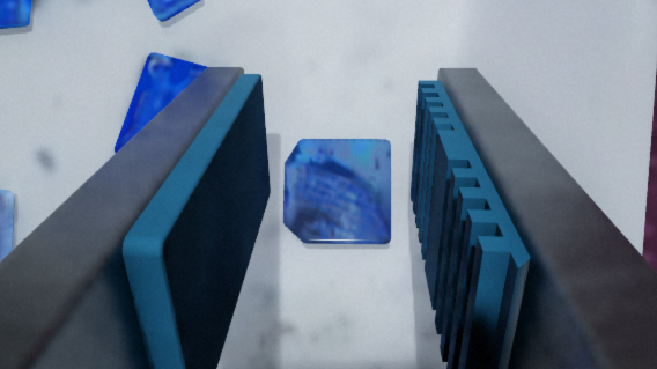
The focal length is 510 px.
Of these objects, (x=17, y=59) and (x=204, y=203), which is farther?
(x=17, y=59)

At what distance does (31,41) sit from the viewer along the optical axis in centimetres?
10.1

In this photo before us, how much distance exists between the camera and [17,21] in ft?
0.322

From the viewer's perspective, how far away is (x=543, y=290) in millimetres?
34

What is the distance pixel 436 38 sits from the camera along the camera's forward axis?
97mm

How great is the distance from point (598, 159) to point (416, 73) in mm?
36

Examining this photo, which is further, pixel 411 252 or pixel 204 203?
pixel 411 252

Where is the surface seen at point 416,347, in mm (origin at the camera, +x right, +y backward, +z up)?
(16, -89, -29)

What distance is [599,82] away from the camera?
7.8 centimetres

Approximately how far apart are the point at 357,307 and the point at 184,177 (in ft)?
0.175

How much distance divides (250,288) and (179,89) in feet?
0.128

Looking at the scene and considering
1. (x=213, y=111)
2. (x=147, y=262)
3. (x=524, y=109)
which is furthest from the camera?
(x=524, y=109)

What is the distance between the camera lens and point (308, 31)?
0.323 ft

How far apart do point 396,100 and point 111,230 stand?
0.068 meters

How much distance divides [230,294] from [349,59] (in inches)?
2.16

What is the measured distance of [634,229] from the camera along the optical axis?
0.074 meters

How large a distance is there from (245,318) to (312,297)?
0.042 ft

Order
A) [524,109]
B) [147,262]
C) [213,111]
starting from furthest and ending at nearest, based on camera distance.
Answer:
[524,109]
[213,111]
[147,262]

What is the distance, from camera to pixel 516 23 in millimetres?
89

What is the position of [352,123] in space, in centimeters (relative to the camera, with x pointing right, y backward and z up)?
(0.4, -9.6, 1.2)

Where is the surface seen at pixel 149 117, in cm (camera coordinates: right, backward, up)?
(-3.3, -9.4, 1.2)

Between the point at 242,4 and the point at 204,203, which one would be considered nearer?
the point at 204,203

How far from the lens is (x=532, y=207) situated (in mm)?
40
